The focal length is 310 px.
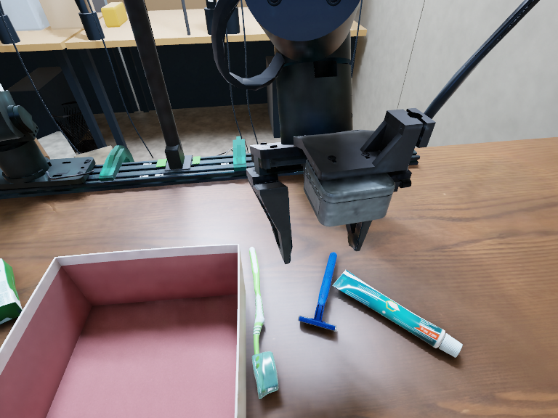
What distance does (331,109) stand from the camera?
0.218 m

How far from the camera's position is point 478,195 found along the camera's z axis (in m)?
0.527

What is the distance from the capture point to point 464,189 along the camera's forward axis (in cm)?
54.1

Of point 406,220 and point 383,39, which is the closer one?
point 406,220

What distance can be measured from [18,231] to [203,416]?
41.3 centimetres

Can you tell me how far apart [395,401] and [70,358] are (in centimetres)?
33.8

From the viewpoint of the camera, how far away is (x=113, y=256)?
0.324 meters

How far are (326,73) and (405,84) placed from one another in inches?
51.20

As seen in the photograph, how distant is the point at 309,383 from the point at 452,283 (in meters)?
0.226

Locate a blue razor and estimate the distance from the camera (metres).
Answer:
(328, 276), 0.387 metres

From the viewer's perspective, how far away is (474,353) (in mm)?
331

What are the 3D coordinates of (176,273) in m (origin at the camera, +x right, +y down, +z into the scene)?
(-0.116, 0.074, 0.351)

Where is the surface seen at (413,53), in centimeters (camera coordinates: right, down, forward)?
(54.4, -63.2, 125.0)

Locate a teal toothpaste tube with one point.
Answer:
(424, 328)

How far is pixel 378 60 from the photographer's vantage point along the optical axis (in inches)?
61.54

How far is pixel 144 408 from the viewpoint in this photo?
0.293m

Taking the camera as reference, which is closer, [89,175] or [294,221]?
[294,221]

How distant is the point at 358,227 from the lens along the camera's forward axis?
264mm

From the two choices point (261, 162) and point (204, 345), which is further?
point (204, 345)
